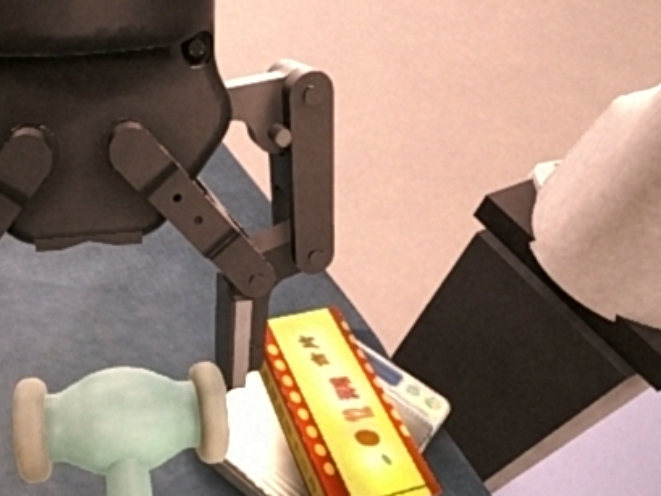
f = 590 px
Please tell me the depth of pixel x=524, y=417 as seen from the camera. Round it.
52cm
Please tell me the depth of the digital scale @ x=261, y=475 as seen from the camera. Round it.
31cm
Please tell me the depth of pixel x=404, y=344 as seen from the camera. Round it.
61cm
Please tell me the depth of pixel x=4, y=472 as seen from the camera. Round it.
28cm
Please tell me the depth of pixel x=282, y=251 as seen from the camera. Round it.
19cm
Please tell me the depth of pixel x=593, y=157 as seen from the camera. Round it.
47cm
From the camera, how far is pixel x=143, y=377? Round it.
18cm
